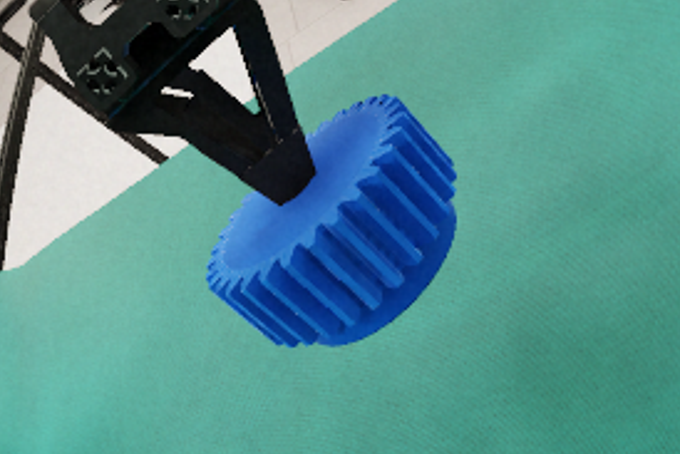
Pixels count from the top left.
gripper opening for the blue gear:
5.2 cm.
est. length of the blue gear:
8.8 cm.
